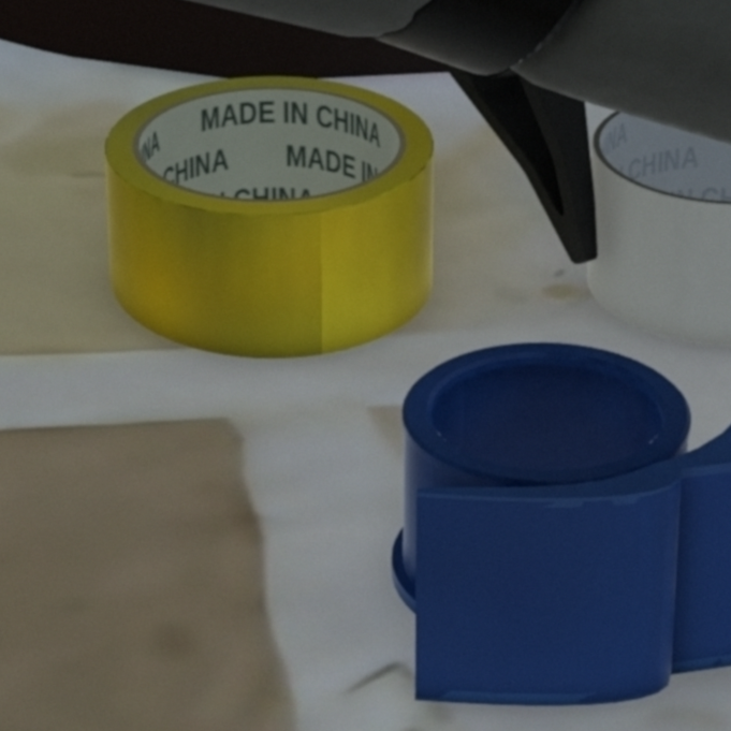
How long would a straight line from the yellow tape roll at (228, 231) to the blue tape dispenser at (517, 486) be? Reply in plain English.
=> That's roughly 16.7 centimetres.
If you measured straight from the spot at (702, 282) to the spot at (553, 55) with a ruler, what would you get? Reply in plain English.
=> About 44.1 centimetres, straight-line.
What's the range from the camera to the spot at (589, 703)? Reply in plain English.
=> Close to 79.1 centimetres.
